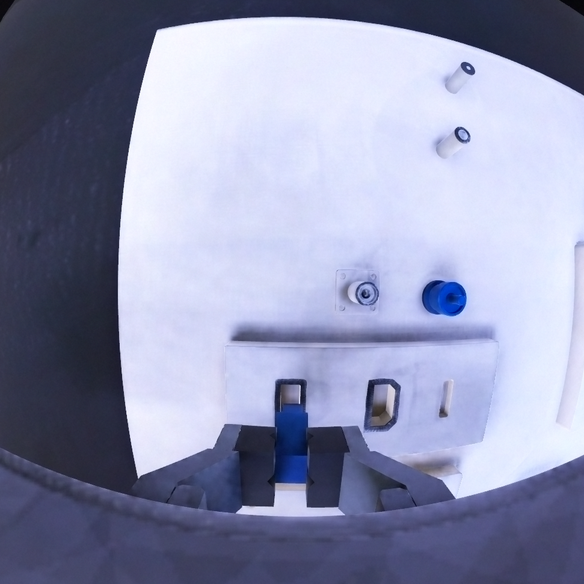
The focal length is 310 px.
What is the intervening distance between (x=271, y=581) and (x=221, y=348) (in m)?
0.104

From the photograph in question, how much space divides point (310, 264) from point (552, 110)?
0.590 ft

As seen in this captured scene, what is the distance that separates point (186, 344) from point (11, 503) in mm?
100

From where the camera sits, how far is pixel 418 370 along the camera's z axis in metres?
0.115

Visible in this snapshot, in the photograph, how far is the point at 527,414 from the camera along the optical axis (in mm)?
125

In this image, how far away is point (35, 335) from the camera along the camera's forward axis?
128 mm

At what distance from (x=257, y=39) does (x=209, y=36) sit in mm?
26

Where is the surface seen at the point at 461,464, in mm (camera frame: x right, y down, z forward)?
(86, 88, 126)

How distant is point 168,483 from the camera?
0.048 meters

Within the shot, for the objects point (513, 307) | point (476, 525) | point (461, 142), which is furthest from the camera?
point (513, 307)

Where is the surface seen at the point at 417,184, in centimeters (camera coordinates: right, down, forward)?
(5.3, -4.5, 12.0)

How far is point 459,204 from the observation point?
12.1 centimetres

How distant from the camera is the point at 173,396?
0.404 feet

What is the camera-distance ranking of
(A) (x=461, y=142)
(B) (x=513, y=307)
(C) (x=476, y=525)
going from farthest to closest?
(B) (x=513, y=307)
(A) (x=461, y=142)
(C) (x=476, y=525)

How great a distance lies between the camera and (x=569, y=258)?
0.401 feet

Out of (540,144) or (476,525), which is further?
(540,144)

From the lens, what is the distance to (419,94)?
118mm

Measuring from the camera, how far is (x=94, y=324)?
0.128 metres

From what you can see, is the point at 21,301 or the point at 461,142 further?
the point at 21,301

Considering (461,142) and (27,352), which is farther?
(27,352)

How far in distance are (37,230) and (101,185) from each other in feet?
0.157

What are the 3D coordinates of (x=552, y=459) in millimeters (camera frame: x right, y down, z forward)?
(164, 106, 127)

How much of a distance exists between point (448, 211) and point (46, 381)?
0.219 metres
